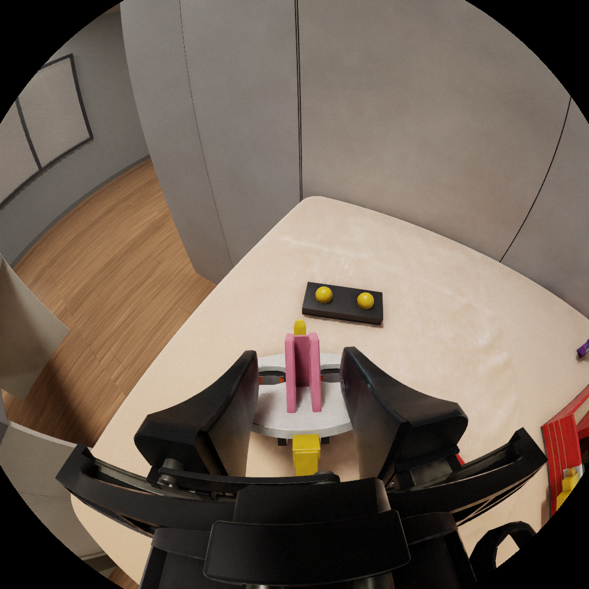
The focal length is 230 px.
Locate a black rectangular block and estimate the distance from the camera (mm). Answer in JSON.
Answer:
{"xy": [344, 302], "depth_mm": 239}

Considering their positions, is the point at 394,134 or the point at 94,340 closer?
the point at 394,134

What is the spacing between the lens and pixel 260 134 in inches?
15.72

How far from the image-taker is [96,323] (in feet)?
3.639

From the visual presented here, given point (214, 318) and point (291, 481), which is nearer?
point (291, 481)

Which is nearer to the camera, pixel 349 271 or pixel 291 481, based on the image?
pixel 291 481

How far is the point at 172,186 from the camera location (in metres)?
0.815

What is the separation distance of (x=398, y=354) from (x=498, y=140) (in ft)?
1.068

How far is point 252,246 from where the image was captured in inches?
28.82

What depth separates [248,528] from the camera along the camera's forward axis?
0.017 meters

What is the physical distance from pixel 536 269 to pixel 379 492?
492 millimetres

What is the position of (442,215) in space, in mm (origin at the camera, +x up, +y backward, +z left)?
(131, -319, -245)

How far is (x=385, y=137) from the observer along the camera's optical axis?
279mm

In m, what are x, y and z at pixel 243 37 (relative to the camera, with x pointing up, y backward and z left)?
(0.478, -0.238, 0.096)

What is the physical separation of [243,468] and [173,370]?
168mm

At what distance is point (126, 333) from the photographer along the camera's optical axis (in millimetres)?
1072

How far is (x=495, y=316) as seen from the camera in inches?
9.09

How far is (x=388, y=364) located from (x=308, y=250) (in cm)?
17.7
